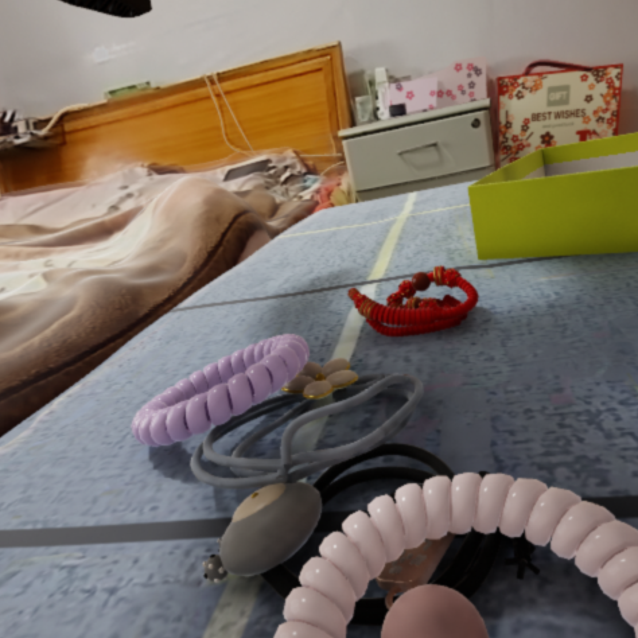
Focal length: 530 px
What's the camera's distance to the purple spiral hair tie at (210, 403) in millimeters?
130

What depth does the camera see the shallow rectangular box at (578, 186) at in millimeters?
218

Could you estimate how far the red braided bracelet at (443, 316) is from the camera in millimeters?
183

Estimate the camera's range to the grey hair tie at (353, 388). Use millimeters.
147

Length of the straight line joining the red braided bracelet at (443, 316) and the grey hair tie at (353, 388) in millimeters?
53

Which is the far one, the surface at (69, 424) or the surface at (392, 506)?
surface at (69, 424)

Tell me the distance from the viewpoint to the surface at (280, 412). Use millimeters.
155

